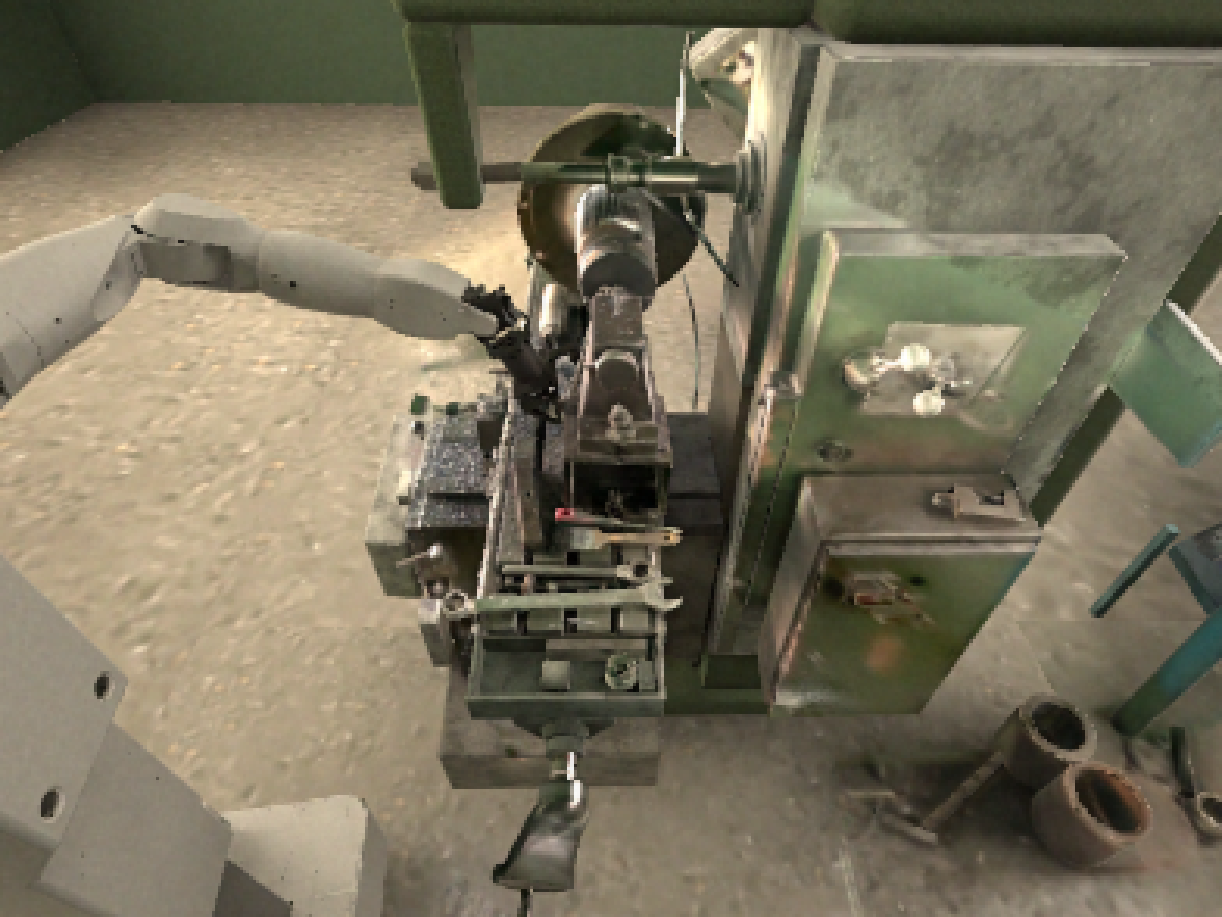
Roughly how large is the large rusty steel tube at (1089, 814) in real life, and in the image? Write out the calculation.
Actual span ≈ 25.0 cm
Edges: (1047, 847), (1133, 782)
Span in pixels = √((1133 - 1047)² + (847 - 782)²) = 108 px
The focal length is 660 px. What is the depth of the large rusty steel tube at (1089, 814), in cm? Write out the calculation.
Depth = focal length · actual span / span in pixels = 660 · 25.0 / 108 = 152.8 cm
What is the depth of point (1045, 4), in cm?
73.4
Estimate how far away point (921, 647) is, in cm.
119.7
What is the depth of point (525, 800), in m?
1.647
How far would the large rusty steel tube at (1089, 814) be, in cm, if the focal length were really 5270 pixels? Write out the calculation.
Depth = focal length · actual span / span in pixels = 5270 · 25.0 / 108 = 1219.9 cm
